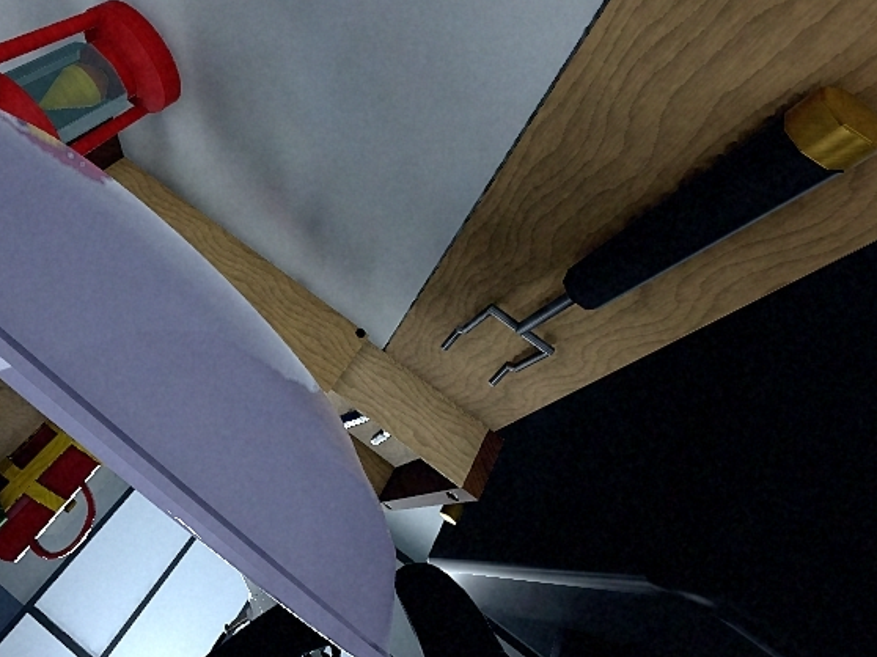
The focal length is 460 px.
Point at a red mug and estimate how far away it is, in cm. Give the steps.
Location: (29, 528)
Endpoints: (23, 492), (70, 552)
Size in the image = √((70 - 23)² + (552 - 492)²) = 76 px
Actual size ≈ 7.1 cm
Distance = focal length × actual size / size in the image = 460 × 7.1 / 76 = 43.0 cm
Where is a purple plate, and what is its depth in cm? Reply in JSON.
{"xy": [168, 326], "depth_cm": 5.6}
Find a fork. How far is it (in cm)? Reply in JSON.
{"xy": [789, 154], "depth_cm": 11.0}
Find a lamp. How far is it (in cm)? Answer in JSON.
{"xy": [60, 77], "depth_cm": 21.2}
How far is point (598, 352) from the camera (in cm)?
21.8
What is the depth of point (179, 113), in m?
0.273
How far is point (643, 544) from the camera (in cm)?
24.6
